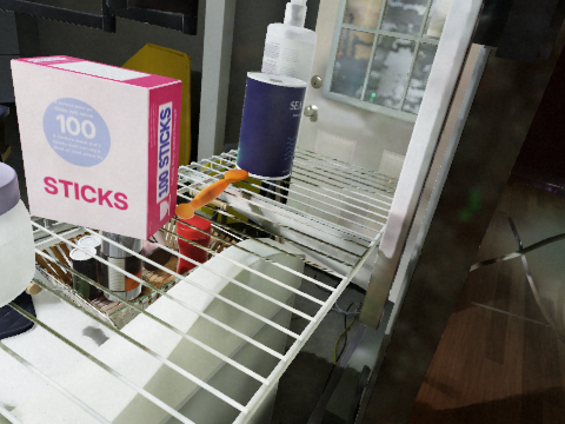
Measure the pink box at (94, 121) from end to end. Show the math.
True size ≈ 15.2 cm
Endpoints: (89, 227), (97, 62)
Size in the image = √((97 - 89)² + (227 - 62)²) = 165 px
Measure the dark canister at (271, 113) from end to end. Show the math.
True size ≈ 15.4 cm
Endpoints: (260, 178), (278, 74)
Size in the image = √((278 - 260)² + (178 - 74)²) = 106 px
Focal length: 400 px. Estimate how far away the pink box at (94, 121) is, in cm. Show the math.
Depth = focal length × true size / size in the image = 400 × 15.2 / 165 = 36.8 cm
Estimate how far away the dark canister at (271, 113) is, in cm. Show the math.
Depth = focal length × true size / size in the image = 400 × 15.4 / 106 = 58.1 cm
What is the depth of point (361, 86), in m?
1.855
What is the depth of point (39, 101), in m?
0.340
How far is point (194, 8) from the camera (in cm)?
86.1
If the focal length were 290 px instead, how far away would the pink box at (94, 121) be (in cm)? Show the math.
Depth = focal length × true size / size in the image = 290 × 15.2 / 165 = 26.7 cm
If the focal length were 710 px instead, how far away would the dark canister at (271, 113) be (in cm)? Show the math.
Depth = focal length × true size / size in the image = 710 × 15.4 / 106 = 103.2 cm
